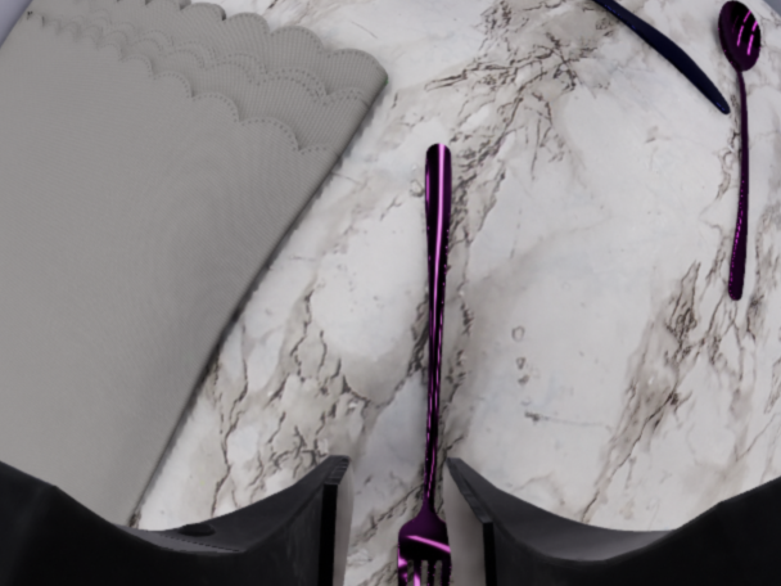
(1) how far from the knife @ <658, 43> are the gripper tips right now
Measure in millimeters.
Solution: 246 mm
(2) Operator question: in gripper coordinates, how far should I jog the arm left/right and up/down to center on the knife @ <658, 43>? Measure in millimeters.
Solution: 148 mm right, then 140 mm up
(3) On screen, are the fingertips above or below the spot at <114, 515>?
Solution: Above
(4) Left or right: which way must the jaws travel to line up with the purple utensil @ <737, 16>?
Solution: Right
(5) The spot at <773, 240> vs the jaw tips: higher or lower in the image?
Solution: Higher
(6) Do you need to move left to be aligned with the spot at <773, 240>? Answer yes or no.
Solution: No
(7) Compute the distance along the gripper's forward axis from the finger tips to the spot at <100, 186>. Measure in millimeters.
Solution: 94 mm
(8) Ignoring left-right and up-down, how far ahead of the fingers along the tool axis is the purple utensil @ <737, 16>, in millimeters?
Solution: 155 mm
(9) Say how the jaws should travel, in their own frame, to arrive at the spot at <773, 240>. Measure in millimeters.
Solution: 214 mm right, then 46 mm up, then 74 mm forward
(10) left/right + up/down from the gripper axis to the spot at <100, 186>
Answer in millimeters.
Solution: 159 mm left, then 65 mm up
